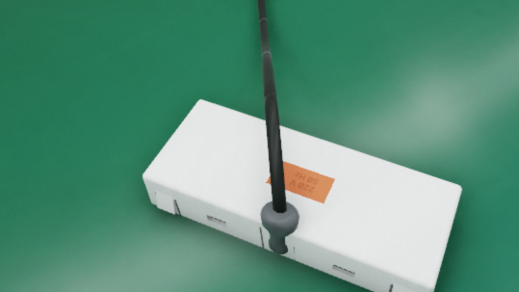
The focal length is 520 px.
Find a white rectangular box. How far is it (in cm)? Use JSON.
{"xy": [195, 167], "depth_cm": 22.6}
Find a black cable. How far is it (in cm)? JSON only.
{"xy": [271, 130], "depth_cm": 19.9}
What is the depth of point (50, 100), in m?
0.282
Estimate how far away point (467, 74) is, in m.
0.297
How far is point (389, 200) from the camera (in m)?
0.216
